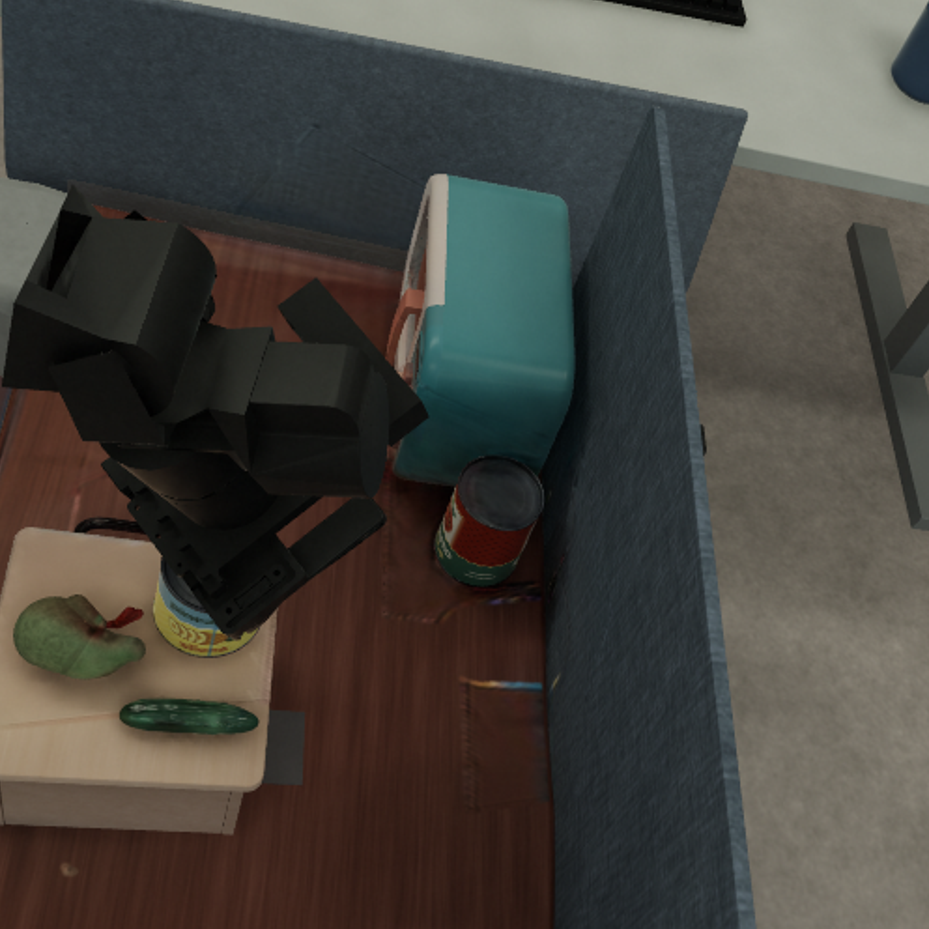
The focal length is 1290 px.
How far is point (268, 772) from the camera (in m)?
0.833
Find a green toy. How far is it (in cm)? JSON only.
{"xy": [42, 634], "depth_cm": 69.9}
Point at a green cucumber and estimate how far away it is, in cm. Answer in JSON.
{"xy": [171, 720], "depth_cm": 71.3}
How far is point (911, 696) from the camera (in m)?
1.848
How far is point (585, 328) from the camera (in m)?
0.991
